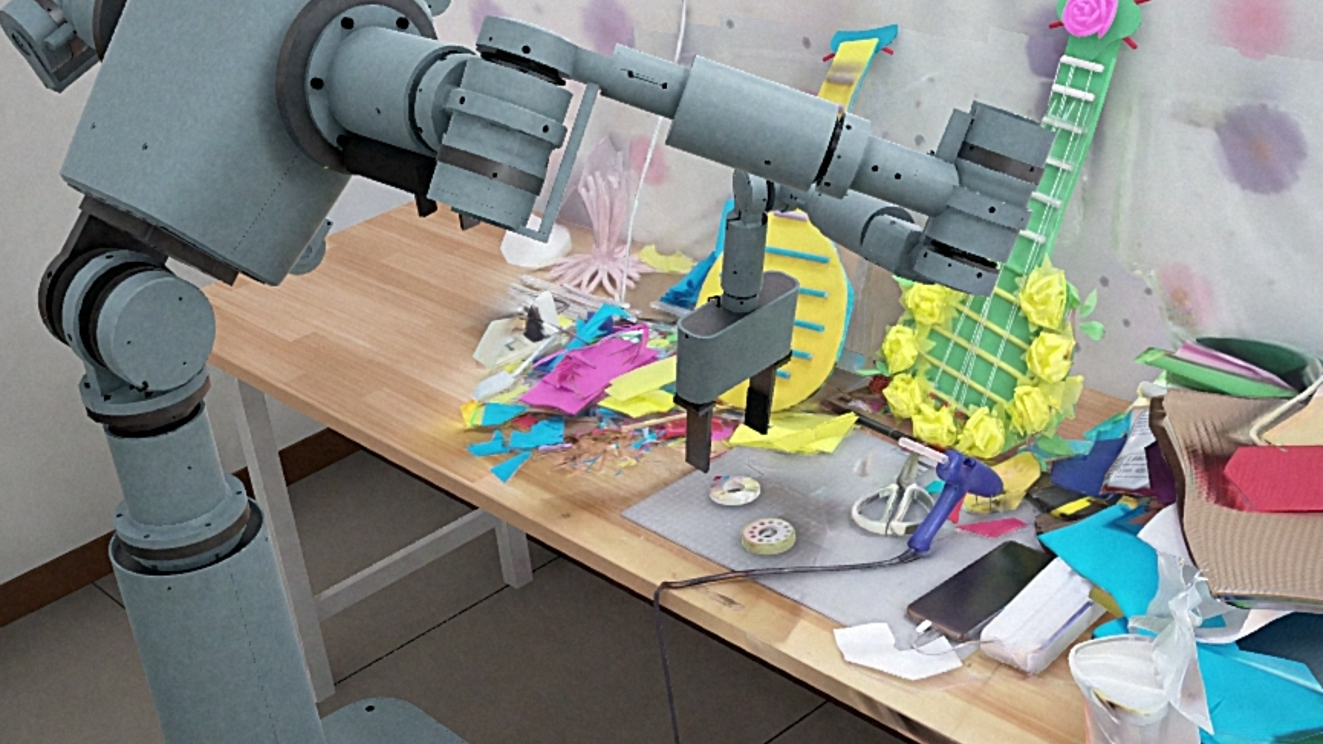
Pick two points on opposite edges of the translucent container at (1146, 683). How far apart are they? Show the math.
Physical size: about 9.7 cm
Opposite edges: (1076, 681), (1201, 676)
Apparent size = sqrt((1201 - 1076)^2 + (681 - 676)^2) = 125 px
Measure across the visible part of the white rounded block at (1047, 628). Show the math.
Physical size: about 6.9 cm
Opposite edges: (1016, 597), (1066, 647)
Apparent size = sqrt((1066 - 1016)^2 + (647 - 597)^2) = 71 px
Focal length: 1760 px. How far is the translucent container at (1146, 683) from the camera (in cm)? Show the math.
Depth = focal length * physical size / apparent size = 1760 * 9.7 / 125 = 136.6 cm
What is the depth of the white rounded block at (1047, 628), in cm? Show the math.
Depth = focal length * physical size / apparent size = 1760 * 6.9 / 71 = 171.0 cm
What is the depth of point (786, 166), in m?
1.38
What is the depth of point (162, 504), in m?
1.72
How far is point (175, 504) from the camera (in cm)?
172.5
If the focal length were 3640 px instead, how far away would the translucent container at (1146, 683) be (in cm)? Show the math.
Depth = focal length * physical size / apparent size = 3640 * 9.7 / 125 = 282.5 cm
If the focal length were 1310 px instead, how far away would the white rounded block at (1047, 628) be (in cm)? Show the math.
Depth = focal length * physical size / apparent size = 1310 * 6.9 / 71 = 127.3 cm
